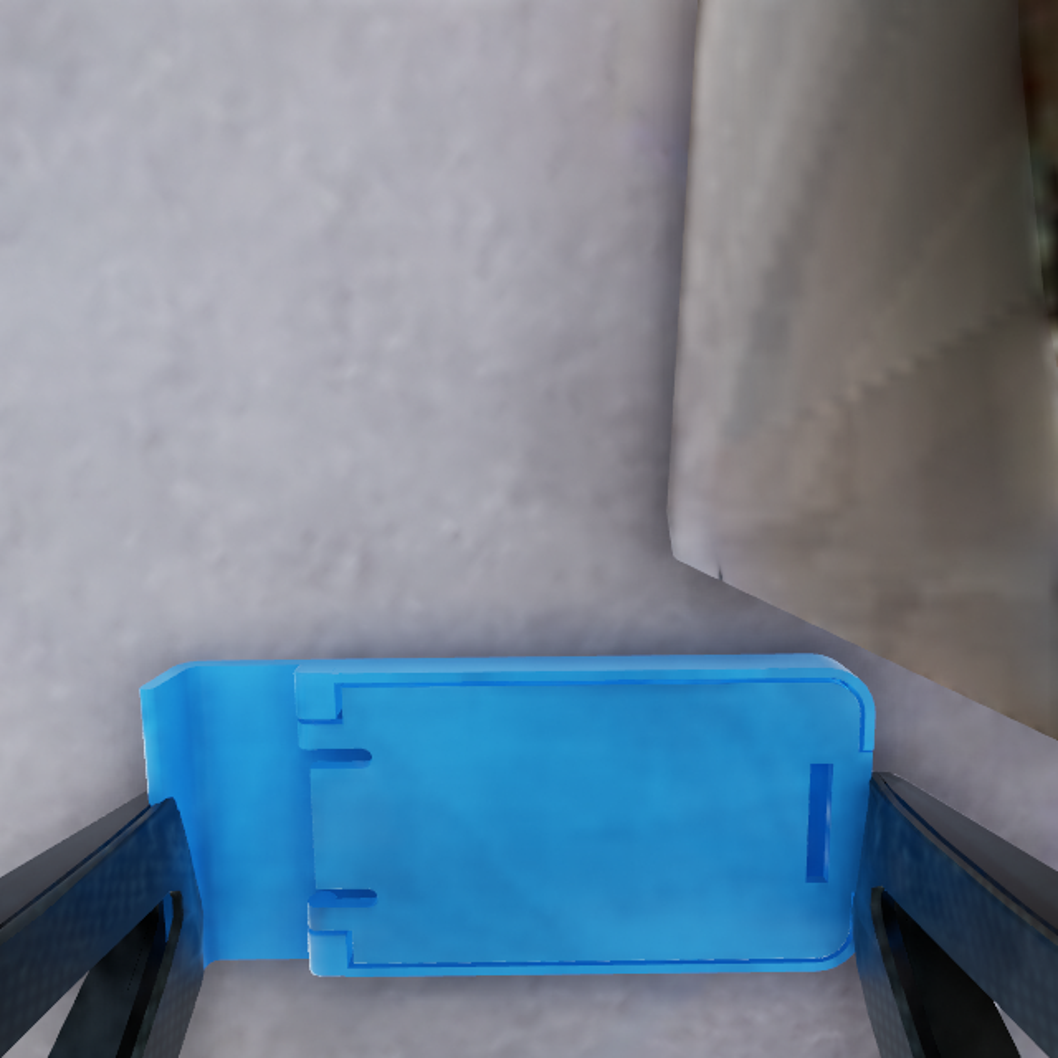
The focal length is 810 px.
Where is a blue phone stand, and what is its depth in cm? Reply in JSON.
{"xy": [331, 870], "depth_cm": 9.2}
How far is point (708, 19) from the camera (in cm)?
7.4
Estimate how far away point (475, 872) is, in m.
0.092
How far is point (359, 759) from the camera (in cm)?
9.3
